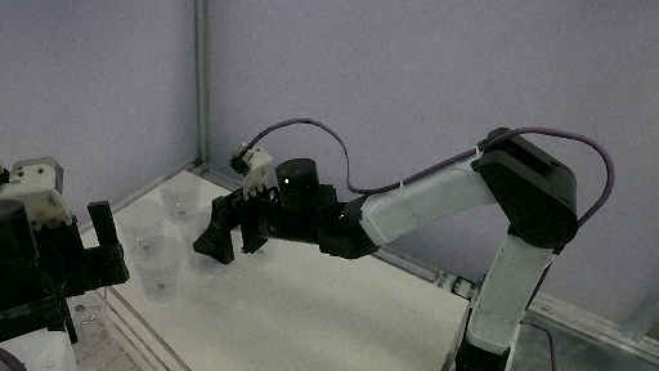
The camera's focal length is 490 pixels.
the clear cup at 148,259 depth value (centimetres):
86.0
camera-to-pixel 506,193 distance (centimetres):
52.7
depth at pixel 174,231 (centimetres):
99.9
